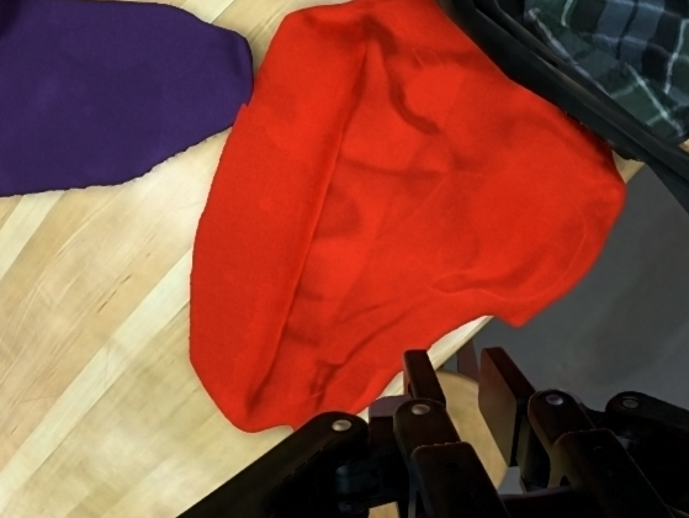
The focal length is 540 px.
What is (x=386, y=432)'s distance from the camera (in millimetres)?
119

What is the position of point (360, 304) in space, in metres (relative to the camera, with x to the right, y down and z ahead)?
(0.011, 0.032, 0.383)

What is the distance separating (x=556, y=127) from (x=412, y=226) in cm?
12.4

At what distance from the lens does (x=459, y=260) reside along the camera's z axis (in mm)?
375

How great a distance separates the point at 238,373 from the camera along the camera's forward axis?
0.408 metres

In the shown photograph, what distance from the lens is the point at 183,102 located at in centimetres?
36.2

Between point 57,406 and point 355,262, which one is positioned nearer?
point 355,262

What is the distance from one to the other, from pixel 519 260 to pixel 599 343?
4.330 feet

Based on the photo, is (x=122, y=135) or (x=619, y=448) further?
(x=122, y=135)

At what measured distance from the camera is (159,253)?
0.390 metres

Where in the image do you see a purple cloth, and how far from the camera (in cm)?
[44, 109], 35.9 cm

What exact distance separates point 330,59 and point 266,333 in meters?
0.206

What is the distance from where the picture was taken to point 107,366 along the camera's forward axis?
0.410 meters

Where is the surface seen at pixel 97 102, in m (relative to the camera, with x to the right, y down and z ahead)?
(-0.184, -0.115, 0.359)

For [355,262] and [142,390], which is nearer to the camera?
[355,262]

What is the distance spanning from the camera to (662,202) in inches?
55.07

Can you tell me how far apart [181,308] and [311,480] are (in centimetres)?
32.5

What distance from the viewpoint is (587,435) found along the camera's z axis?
0.309 ft
